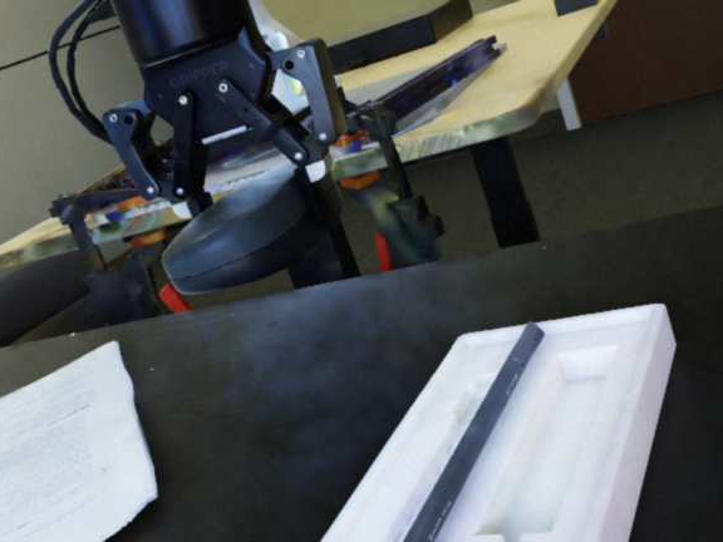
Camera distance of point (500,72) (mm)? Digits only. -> 1078
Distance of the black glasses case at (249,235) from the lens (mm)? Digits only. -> 502
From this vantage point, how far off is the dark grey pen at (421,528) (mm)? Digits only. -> 276
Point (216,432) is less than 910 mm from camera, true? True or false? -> True
